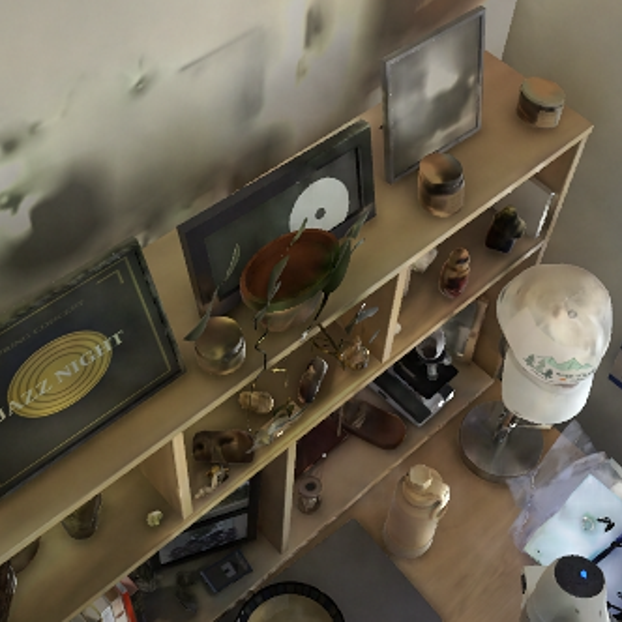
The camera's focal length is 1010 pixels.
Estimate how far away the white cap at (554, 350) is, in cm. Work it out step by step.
Actual size ≈ 26.1 cm
Opposite edges: (554, 264), (554, 422)
Size in pixels = 422 - 264 = 158 px
Distance from the camera = focal length × actual size / size in pixels = 1010 × 26.1 / 158 = 166.8 cm
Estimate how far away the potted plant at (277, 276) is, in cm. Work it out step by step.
Actual size ≈ 10.9 cm
Opposite edges: (249, 261), (325, 302)
Size in pixels = √((325 - 249)² + (302 - 261)²) = 86 px
Distance from the camera = focal length × actual size / size in pixels = 1010 × 10.9 / 86 = 128.0 cm
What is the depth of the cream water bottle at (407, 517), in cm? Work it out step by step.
Actual size ≈ 8.6 cm
Opposite edges: (389, 512), (436, 525)
Size in pixels = √((436 - 389)² + (525 - 512)²) = 49 px
Distance from the camera = focal length × actual size / size in pixels = 1010 × 8.6 / 49 = 177.3 cm
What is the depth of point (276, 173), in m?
1.24
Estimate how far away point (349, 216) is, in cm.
137.7
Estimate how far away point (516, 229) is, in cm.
168.4
